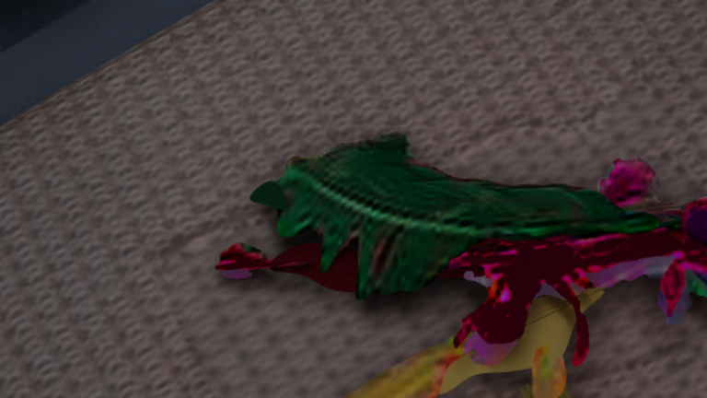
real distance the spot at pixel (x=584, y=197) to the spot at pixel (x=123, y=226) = 168 millimetres
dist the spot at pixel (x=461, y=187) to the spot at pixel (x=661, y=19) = 112 millimetres
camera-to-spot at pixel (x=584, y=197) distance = 825 millimetres
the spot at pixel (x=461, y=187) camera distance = 832 millimetres
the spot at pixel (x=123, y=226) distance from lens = 850 millimetres
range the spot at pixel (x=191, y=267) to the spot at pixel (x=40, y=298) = 55 millimetres
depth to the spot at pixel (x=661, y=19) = 881 millimetres
